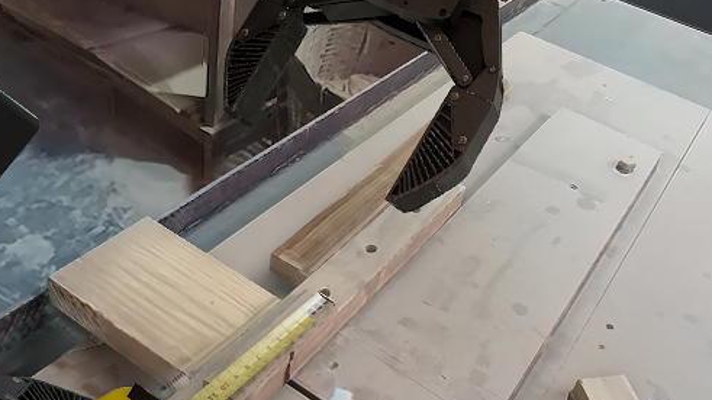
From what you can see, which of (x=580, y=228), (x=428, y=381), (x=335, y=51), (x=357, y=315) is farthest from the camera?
(x=335, y=51)

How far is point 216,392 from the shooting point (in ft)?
1.414

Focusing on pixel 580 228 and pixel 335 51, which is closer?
pixel 580 228

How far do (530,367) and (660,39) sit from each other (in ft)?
2.598

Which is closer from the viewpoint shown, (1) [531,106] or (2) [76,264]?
(2) [76,264]

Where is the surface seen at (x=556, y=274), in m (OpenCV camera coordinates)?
(0.168, 0.063, 0.602)

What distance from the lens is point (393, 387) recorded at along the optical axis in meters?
0.491

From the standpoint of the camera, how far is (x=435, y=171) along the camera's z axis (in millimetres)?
365

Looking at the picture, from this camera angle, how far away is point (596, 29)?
3.673 feet

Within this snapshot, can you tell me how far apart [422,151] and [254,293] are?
0.213m

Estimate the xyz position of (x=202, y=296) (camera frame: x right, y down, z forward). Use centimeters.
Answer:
(-10.8, 6.8, 52.0)

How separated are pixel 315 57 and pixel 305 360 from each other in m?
1.641

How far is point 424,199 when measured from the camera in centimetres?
38.1

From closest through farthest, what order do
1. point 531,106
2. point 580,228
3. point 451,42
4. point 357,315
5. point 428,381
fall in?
point 451,42 < point 428,381 < point 357,315 < point 580,228 < point 531,106

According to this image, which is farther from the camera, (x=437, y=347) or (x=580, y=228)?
(x=580, y=228)

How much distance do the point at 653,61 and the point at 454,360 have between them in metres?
0.731

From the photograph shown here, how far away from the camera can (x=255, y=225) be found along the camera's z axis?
2.053 ft

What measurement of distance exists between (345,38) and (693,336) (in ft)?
5.459

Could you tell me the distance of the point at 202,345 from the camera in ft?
1.597

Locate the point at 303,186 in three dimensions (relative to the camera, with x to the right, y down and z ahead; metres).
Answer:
(-0.048, -0.013, 0.677)

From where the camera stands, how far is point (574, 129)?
0.795 meters

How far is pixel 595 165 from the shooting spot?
743 millimetres

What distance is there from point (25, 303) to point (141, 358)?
93mm
